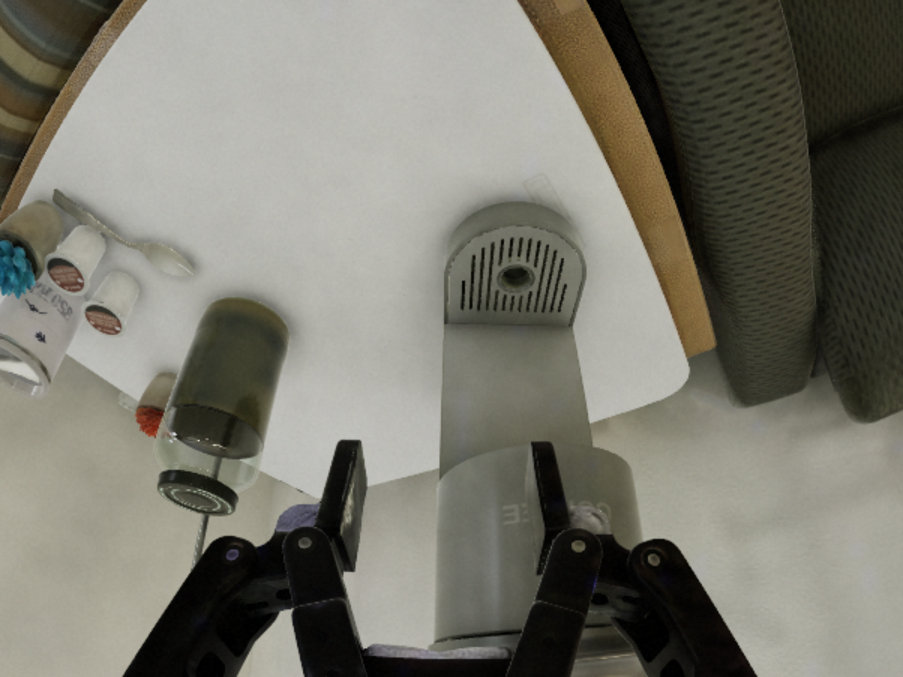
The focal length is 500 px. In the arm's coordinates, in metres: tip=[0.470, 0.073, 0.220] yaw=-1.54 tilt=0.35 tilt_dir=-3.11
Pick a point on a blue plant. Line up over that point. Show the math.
Blue plant: pixel (23, 254)
Going straight down, the gripper lands at: (450, 133)
Offset right in the image ≈ -0.338 m
Offset up in the image ≈ -0.026 m
Image right, in the arm's axes = (cos(yaw), sin(yaw)) = (cos(-1.54), sin(-1.54)) = (0.031, -1.000)
Image up, in the arm's axes = (-sin(yaw), cos(yaw)) = (1.000, 0.031)
Move = offset right · image right + offset up · image up = -0.338 · (0.031, -1.000) + (-0.026) · (1.000, 0.031) = (-0.036, 0.337) m
New position = tip + move = (0.470, 0.073) + (-0.036, 0.337) = (0.434, 0.410) m
Length of the move = √((-0.036)² + 0.337²) = 0.339 m
Lined up to begin with (within 0.02 m)? 0.339 ≥ 0.02, so no
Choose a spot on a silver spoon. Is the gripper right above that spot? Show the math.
Silver spoon: pixel (159, 252)
Going straight down, the gripper lands at: (450, 133)
Offset right in the image ≈ -0.251 m
Offset up in the image ≈ -0.088 m
Image right, in the arm's axes = (cos(yaw), sin(yaw)) = (cos(-1.54), sin(-1.54)) = (0.031, -1.000)
Image up, in the arm's axes = (-sin(yaw), cos(yaw)) = (1.000, 0.031)
Move = offset right · image right + offset up · image up = -0.251 · (0.031, -1.000) + (-0.088) · (1.000, 0.031) = (-0.096, 0.248) m
New position = tip + move = (0.470, 0.073) + (-0.096, 0.248) = (0.374, 0.321) m
Length of the move = √((-0.096)² + 0.248²) = 0.266 m
Lined up (within 0.02 m)? 0.266 ≥ 0.02, so no
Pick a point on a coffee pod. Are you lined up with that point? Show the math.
Coffee pod: pixel (80, 254)
Going straight down, the gripper lands at: (450, 133)
Offset right in the image ≈ -0.307 m
Offset up in the image ≈ -0.056 m
Image right, in the arm's axes = (cos(yaw), sin(yaw)) = (cos(-1.54), sin(-1.54)) = (0.031, -1.000)
Image up, in the arm's axes = (-sin(yaw), cos(yaw)) = (1.000, 0.031)
Move = offset right · image right + offset up · image up = -0.307 · (0.031, -1.000) + (-0.056) · (1.000, 0.031) = (-0.066, 0.305) m
New position = tip + move = (0.470, 0.073) + (-0.066, 0.305) = (0.404, 0.378) m
Length of the move = √((-0.066)² + 0.305²) = 0.312 m
Lined up (within 0.02 m)? 0.312 ≥ 0.02, so no
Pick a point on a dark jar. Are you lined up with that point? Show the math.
Dark jar: pixel (209, 418)
Going straight down, the gripper lands at: (450, 133)
Offset right in the image ≈ -0.179 m
Offset up in the image ≈ -0.147 m
Image right, in the arm's axes = (cos(yaw), sin(yaw)) = (cos(-1.54), sin(-1.54)) = (0.031, -1.000)
Image up, in the arm's axes = (-sin(yaw), cos(yaw)) = (1.000, 0.031)
Move = offset right · image right + offset up · image up = -0.179 · (0.031, -1.000) + (-0.147) · (1.000, 0.031) = (-0.153, 0.174) m
New position = tip + move = (0.470, 0.073) + (-0.153, 0.174) = (0.317, 0.247) m
Length of the move = √((-0.153)² + 0.174²) = 0.232 m
Lined up (within 0.02 m)? 0.232 ≥ 0.02, so no
